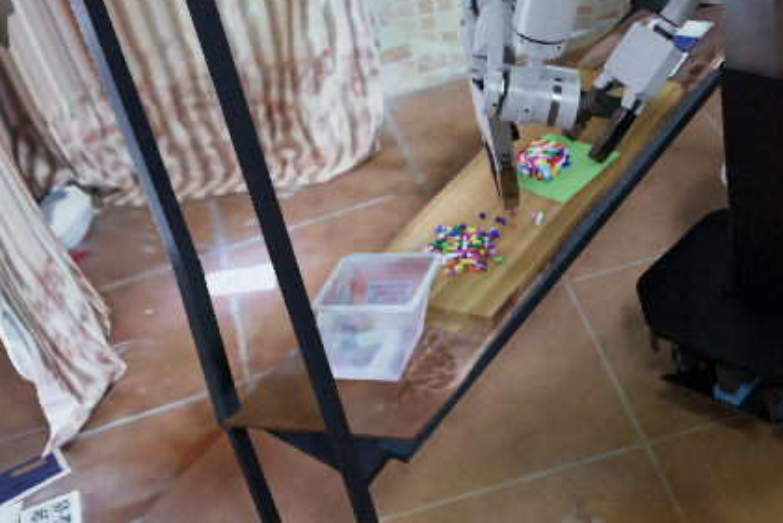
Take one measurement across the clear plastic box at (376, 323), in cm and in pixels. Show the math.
Physical size ≈ 23.4 cm
Edge pixels: (376, 253), (376, 379)
Size in pixels = 379 − 253 = 126 px
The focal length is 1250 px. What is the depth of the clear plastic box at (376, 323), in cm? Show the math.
Distance = focal length × physical size / size in pixels = 1250 × 23.4 / 126 = 232.1 cm
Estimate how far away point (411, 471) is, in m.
2.679
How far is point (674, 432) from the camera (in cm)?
263.0
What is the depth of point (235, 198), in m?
3.747
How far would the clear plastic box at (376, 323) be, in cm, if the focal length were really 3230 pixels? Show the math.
Distance = focal length × physical size / size in pixels = 3230 × 23.4 / 126 = 599.9 cm
